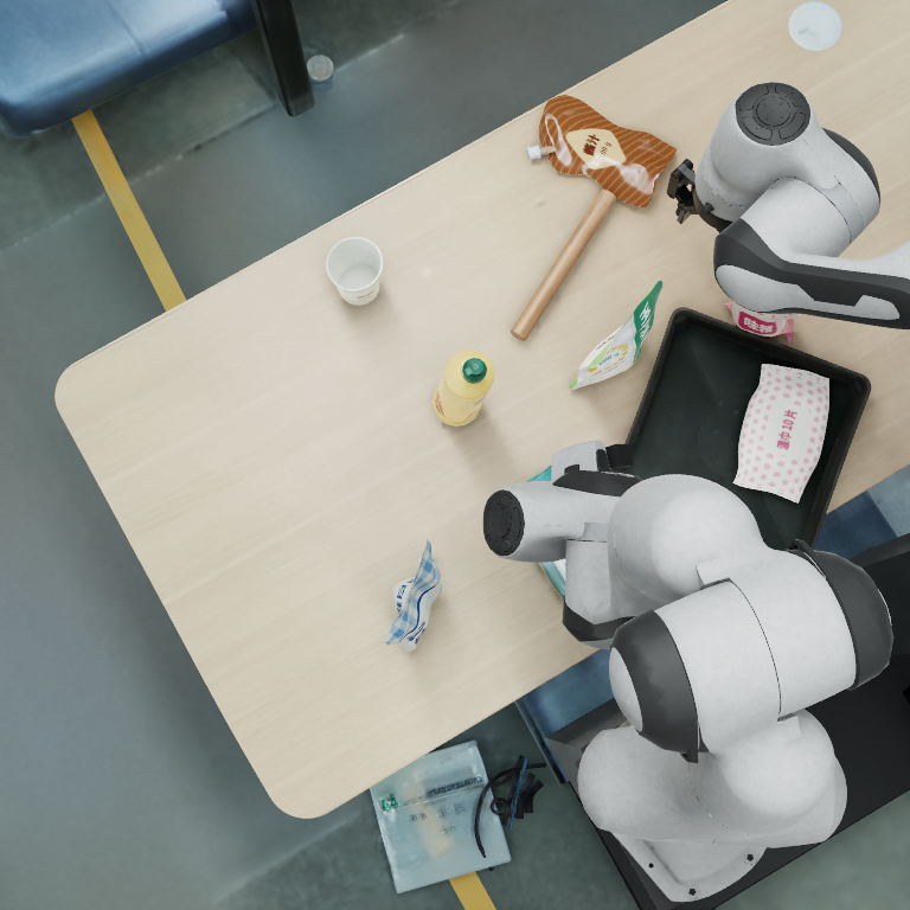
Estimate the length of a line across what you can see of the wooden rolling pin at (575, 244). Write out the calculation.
Physical span ≈ 24.5 cm
Edges: (516, 337), (610, 192)
Apparent span = √((610 - 516)² + (337 - 192)²) = 173 px
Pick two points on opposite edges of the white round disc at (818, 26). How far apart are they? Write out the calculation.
Physical span ≈ 7.7 cm
Edges: (788, 26), (842, 26)
Apparent span = 842 - 788 = 54 px
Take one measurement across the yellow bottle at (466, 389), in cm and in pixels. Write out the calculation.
Physical span ≈ 5.9 cm
Edges: (442, 377), (484, 398)
Apparent span = √((484 - 442)² + (398 - 377)²) = 47 px
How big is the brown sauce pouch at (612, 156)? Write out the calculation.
Physical span ≈ 18.5 cm
Edges: (540, 121), (657, 178)
Apparent span = √((657 - 540)² + (178 - 121)²) = 130 px
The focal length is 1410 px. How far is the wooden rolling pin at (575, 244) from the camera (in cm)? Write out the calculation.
Depth = focal length × physical span / apparent span = 1410 × 24.5 / 173 = 199.7 cm
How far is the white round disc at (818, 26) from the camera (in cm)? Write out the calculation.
Depth = focal length × physical span / apparent span = 1410 × 7.7 / 54 = 201.1 cm
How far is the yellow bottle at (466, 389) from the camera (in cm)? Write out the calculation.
Depth = focal length × physical span / apparent span = 1410 × 5.9 / 47 = 177.0 cm
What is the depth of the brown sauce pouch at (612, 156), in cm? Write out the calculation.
Depth = focal length × physical span / apparent span = 1410 × 18.5 / 130 = 200.7 cm
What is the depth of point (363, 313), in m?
1.933
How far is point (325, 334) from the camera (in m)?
1.928
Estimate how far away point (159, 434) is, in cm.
190.2
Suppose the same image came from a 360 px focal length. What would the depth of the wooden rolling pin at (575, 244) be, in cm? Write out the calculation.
Depth = focal length × physical span / apparent span = 360 × 24.5 / 173 = 51.0 cm
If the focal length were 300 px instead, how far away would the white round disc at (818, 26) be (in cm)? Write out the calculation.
Depth = focal length × physical span / apparent span = 300 × 7.7 / 54 = 42.8 cm
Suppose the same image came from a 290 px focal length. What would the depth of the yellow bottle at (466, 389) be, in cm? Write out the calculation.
Depth = focal length × physical span / apparent span = 290 × 5.9 / 47 = 36.4 cm
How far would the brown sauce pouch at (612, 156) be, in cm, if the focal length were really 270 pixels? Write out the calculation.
Depth = focal length × physical span / apparent span = 270 × 18.5 / 130 = 38.4 cm
